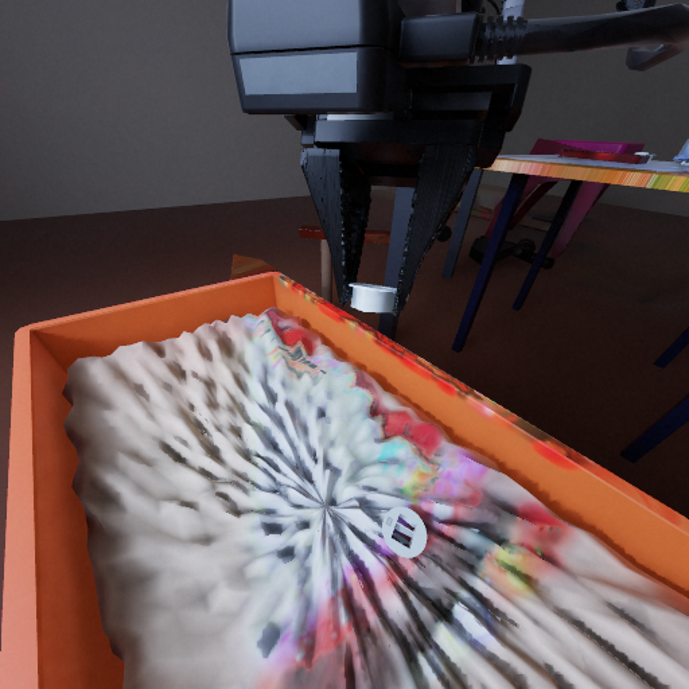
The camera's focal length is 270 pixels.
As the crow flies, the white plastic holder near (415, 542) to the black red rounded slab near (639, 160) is 29.0 inches.
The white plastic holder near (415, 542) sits 7.7 inches from the camera.
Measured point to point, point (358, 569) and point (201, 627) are 4.0 inches apart.
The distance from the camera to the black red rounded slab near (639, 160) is 19.4 inches.
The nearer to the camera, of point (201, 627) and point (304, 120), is point (304, 120).
